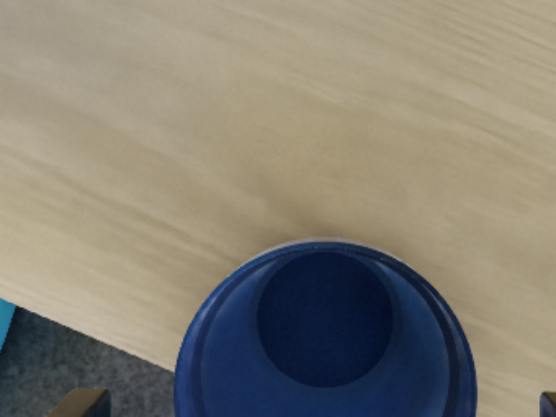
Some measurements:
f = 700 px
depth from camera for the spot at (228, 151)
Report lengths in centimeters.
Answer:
It's roughly 25.8cm from the lens.
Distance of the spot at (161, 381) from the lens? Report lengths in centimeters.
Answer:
The camera is 47.5cm from the spot at (161, 381).
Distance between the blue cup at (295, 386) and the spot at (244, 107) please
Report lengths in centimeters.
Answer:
Roughly 10.3cm.
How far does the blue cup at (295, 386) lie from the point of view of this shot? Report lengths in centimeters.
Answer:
Looks like 25.8cm.
